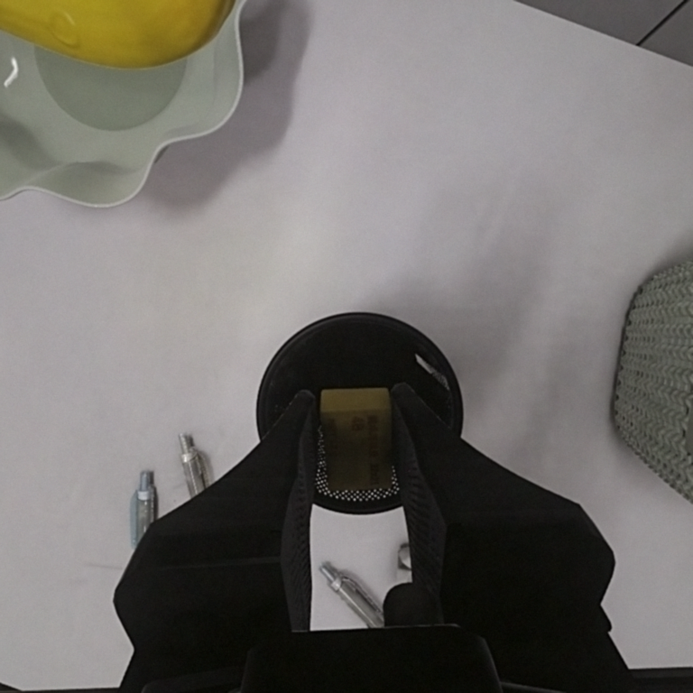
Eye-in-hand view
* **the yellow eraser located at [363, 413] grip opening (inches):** 0.8
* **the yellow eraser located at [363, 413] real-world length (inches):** 1.3
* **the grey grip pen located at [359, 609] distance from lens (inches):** 10.1
